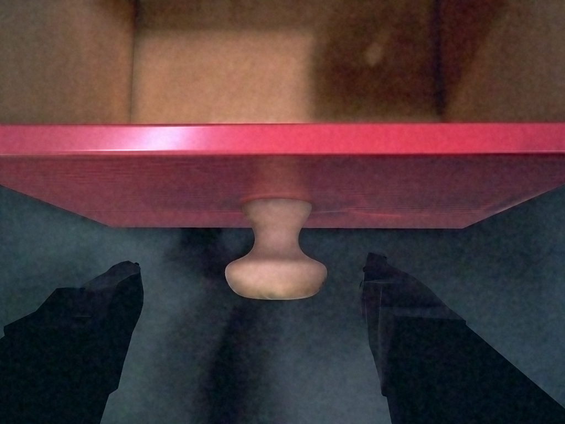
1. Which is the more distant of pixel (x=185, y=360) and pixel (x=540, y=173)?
pixel (x=185, y=360)
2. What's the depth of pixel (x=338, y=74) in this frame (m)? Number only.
0.183
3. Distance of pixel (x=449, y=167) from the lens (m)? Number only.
0.095
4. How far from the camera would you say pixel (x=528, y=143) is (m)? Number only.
0.086
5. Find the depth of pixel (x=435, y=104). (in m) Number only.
0.180
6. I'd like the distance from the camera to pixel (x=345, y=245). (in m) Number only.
0.186
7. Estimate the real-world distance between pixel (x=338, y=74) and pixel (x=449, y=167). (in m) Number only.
0.097
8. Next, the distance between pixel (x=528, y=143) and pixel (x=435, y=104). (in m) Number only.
0.098
